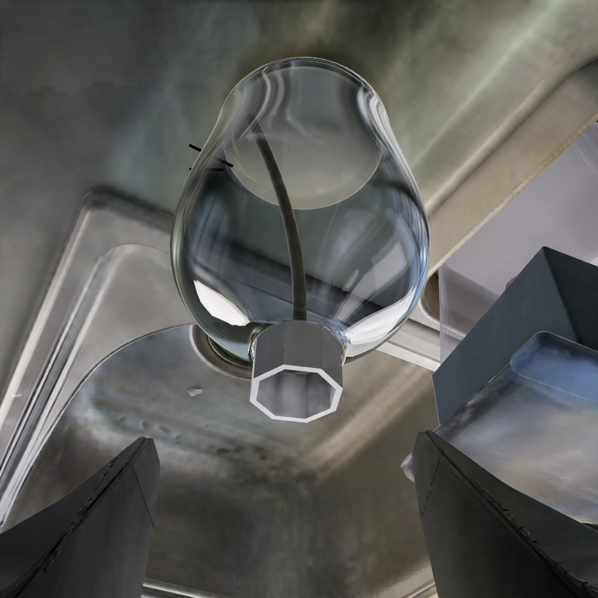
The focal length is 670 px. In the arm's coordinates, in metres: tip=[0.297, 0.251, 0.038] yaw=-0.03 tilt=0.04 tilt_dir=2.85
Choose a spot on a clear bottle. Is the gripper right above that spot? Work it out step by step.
Clear bottle: pixel (270, 280)
Going straight down, the gripper lands at: (290, 256)
Gap right in the picture: about -0.004 m
Gap up in the picture: about 0.014 m (as if seen from straight overhead; perspective puts the point's pixel below the landing spot)
Picture right, in the arm's axes = (cos(yaw), sin(yaw)) = (cos(-0.03), sin(-0.03)) = (1.000, -0.030)
Picture up, in the arm's axes = (-sin(yaw), cos(yaw)) = (0.030, 1.000)
Move = gap right * picture right + gap up * picture up = -0.004 * (1.000, -0.030) + 0.014 * (0.030, 1.000) = (-0.004, 0.014) m
New position = tip + move = (0.297, 0.251) + (-0.004, 0.014) = (0.293, 0.265) m
Length of the move = sqrt((-0.004)^2 + 0.014^2) = 0.015 m
Lined up (within 0.02 m)? 0.015 < 0.02, so yes
